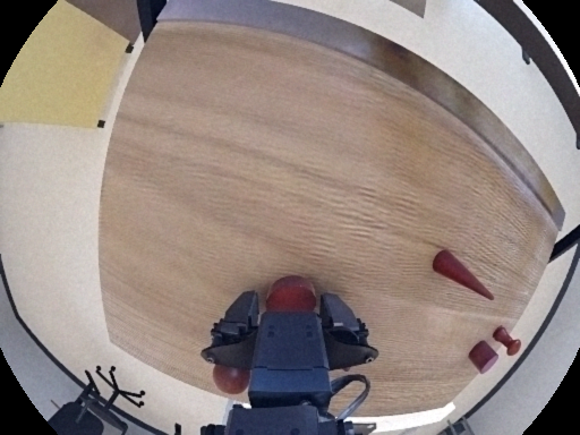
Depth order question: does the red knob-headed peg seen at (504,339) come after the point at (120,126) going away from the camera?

Yes

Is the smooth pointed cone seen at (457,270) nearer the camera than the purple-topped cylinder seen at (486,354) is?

Yes

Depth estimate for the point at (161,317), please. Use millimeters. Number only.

192

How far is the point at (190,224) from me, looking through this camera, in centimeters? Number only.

16.8

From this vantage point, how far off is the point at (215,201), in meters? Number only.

0.163

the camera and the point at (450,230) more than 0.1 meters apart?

Yes

